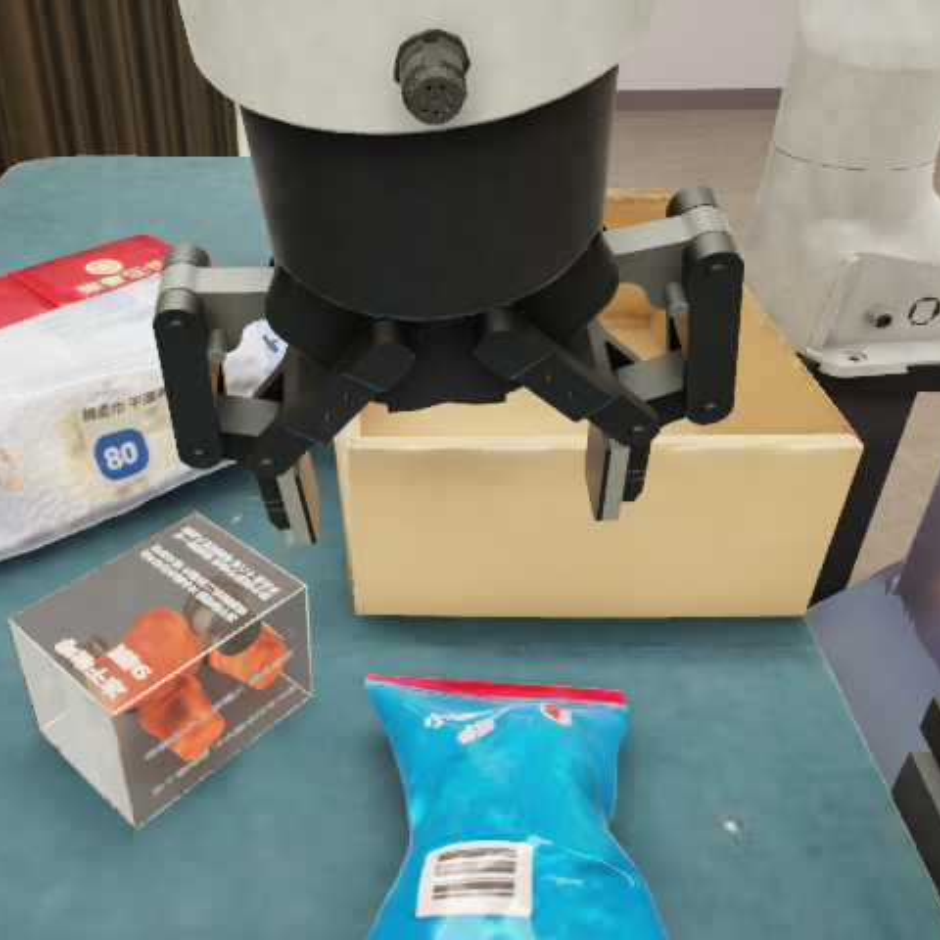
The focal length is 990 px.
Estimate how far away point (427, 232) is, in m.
0.181
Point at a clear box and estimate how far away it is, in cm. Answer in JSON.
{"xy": [138, 666], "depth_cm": 41.8}
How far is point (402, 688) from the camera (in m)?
0.462
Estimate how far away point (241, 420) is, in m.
0.275
